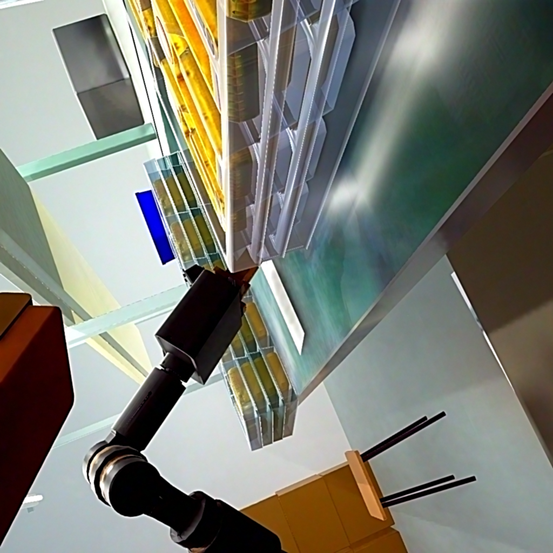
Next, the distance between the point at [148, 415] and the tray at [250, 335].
37.3 centimeters
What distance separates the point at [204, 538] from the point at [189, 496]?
4.7 centimeters
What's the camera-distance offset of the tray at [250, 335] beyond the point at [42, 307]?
97.3 centimeters
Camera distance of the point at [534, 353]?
66.6 centimeters
